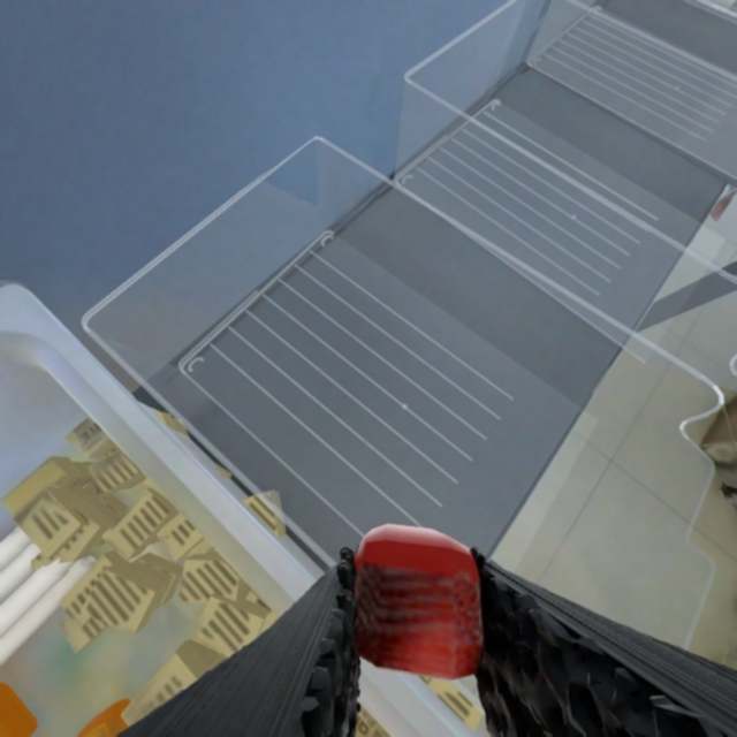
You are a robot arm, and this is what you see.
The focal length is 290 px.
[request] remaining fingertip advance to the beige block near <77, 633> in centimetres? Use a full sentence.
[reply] The fingertips would draw even with the beige block near <77, 633> after a forward move of 10.5 cm.
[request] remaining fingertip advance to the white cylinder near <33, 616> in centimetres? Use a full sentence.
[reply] The fingertips would draw even with the white cylinder near <33, 616> after a forward move of 10.5 cm.
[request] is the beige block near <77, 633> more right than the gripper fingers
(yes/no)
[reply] no
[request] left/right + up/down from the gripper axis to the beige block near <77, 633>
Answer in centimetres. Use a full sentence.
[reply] The in-plane displacement from the gripper axis to the beige block near <77, 633> amounts to 17.9 cm left and 10.8 cm down.
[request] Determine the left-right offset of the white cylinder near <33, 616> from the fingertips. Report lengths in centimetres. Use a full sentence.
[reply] The lateral offset of the white cylinder near <33, 616> from the gripper fingertips is 20.4 cm left.
